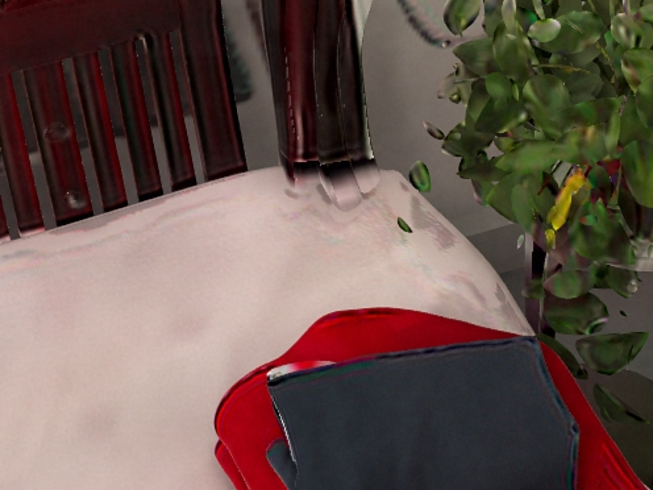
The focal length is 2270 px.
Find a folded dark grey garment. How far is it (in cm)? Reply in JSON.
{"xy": [367, 431], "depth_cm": 229.2}
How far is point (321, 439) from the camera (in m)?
2.287
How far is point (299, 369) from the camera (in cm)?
235.7
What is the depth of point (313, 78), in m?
2.742
